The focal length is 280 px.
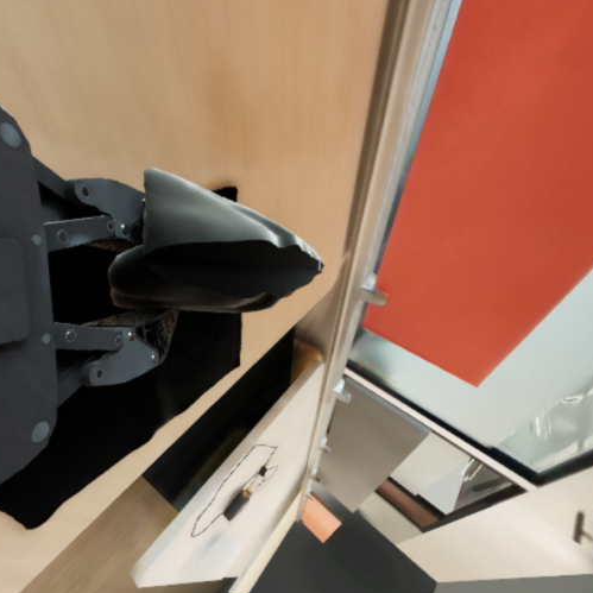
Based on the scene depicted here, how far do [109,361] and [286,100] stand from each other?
0.34 meters

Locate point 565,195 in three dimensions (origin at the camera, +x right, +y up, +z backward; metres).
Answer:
(0.378, 0.140, -0.459)

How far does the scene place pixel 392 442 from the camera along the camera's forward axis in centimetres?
111.4

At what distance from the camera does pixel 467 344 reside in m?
0.68

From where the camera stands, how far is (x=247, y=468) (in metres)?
0.79

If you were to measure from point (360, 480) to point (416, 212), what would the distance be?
1485 mm

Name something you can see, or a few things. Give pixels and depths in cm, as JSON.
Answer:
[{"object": "black cloth", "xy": [191, 227], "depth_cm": 12.2}]

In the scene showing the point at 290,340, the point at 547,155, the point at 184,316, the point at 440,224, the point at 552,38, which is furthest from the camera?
the point at 290,340

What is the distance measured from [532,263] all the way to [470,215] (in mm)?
128

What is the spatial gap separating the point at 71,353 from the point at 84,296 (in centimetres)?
15.6

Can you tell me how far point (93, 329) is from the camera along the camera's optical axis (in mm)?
95

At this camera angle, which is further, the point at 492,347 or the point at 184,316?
the point at 492,347

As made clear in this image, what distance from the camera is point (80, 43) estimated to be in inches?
6.35

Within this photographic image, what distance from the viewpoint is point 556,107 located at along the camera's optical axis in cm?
41.7

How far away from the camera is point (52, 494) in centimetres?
26.9

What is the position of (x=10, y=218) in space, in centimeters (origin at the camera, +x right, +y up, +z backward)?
(-6.2, 1.6, -5.4)

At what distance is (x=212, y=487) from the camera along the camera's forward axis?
65.1cm

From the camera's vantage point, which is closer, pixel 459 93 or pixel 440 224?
pixel 459 93
